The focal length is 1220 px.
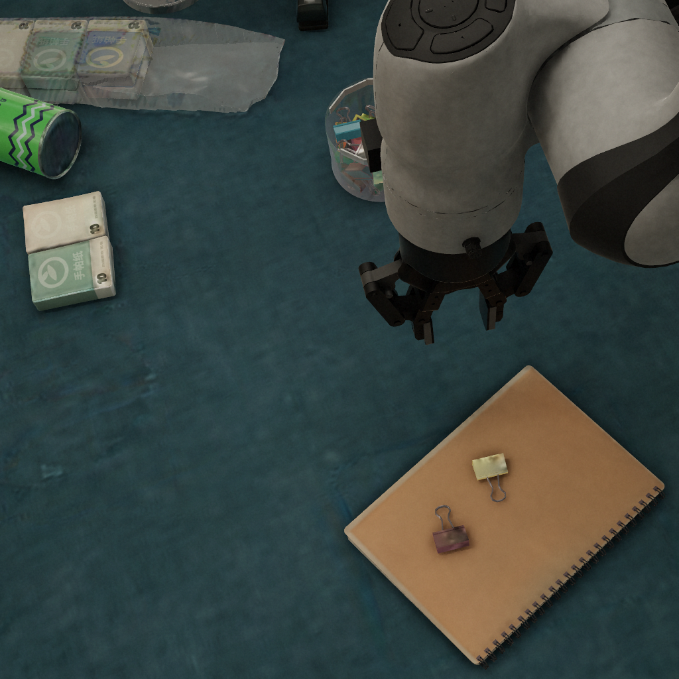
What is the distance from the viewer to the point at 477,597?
920 mm

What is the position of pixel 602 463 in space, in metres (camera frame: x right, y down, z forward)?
(0.207, 0.097, 0.963)

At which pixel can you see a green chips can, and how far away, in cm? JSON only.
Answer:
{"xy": [56, 143], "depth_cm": 113.2}

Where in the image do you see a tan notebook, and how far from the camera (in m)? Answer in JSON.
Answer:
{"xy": [538, 548], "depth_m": 0.934}

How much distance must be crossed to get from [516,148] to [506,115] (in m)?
0.06

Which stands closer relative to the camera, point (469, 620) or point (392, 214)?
point (392, 214)

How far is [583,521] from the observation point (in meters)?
0.94

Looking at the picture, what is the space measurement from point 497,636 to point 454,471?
0.14m

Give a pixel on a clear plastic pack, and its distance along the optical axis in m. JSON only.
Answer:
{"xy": [233, 63], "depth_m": 1.179}

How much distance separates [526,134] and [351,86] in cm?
41.2

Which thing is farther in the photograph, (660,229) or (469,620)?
(469,620)

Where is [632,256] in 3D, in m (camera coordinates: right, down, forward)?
(0.157, -0.044, 0.652)

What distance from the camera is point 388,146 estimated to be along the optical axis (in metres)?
0.70

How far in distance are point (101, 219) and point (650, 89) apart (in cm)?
61.1

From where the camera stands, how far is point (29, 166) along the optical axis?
1.13m

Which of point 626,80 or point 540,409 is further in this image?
point 540,409

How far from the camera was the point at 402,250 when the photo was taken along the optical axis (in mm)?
820

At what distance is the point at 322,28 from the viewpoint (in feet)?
3.99

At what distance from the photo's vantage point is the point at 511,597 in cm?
91.8

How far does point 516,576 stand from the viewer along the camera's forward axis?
0.93m
